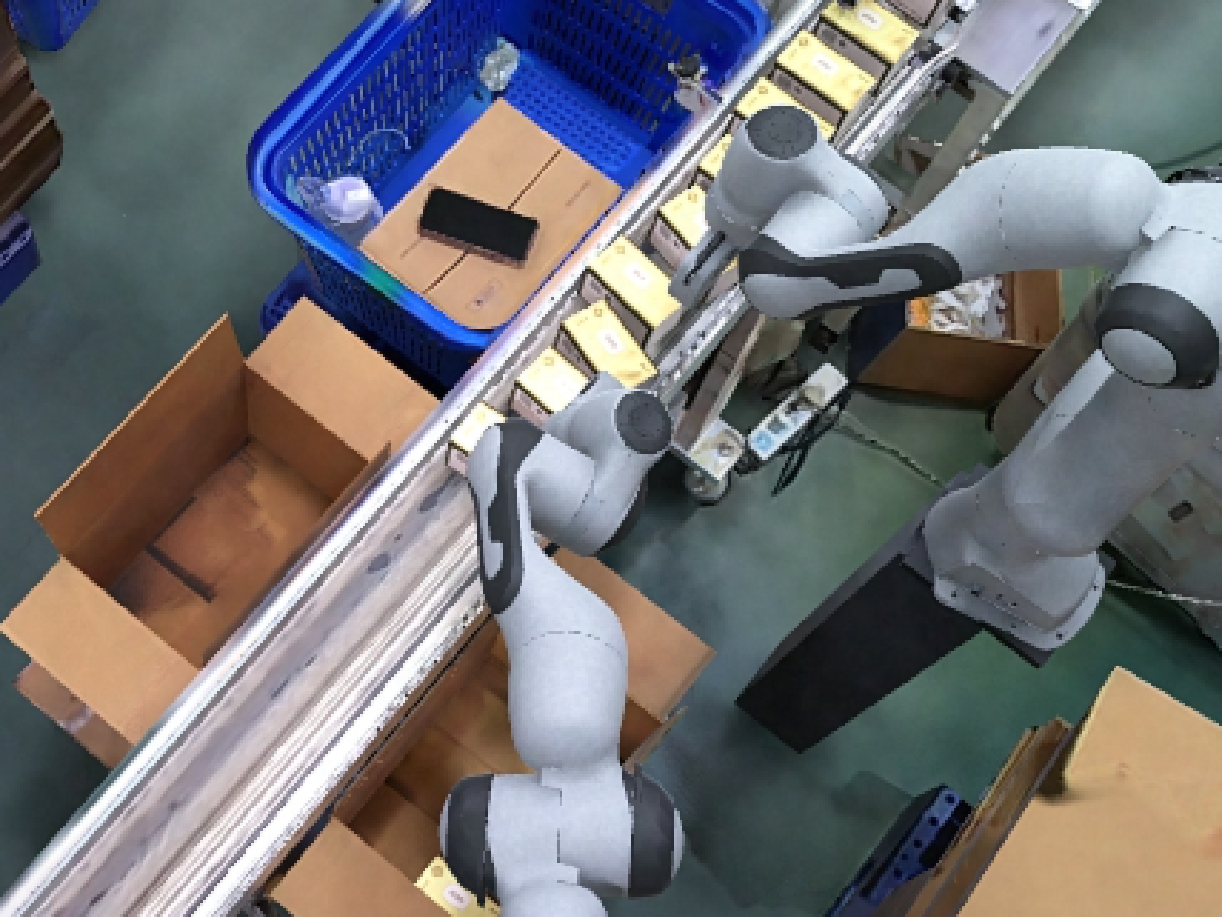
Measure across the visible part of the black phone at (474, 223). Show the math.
Physical span ≈ 16.8 cm
Edge pixels: (423, 206), (533, 243)
Span in the image = sqrt((533 - 423)^2 + (243 - 206)^2) = 116 px
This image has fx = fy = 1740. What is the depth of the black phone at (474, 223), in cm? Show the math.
Distance from the camera = focal length * physical span / span in the image = 1740 * 16.8 / 116 = 252.0 cm
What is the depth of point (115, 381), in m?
3.11
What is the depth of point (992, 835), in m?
2.28
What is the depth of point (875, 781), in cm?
295.0
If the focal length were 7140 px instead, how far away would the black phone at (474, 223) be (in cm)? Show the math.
Distance from the camera = focal length * physical span / span in the image = 7140 * 16.8 / 116 = 1034.1 cm
